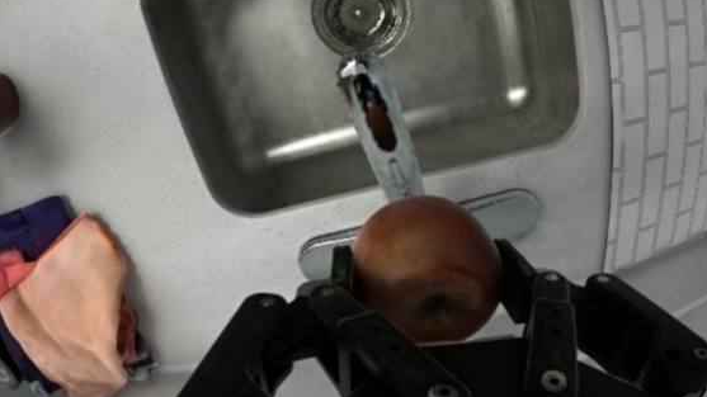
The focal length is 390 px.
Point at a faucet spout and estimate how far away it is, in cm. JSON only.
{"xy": [389, 141], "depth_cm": 18.8}
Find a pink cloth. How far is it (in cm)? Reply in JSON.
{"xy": [5, 270], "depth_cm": 36.2}
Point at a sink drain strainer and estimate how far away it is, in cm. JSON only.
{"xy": [352, 14], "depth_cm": 45.2}
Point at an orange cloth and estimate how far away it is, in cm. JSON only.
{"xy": [55, 299], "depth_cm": 33.9}
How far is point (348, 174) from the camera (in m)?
0.436
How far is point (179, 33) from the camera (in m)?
0.370
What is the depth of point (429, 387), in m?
0.071
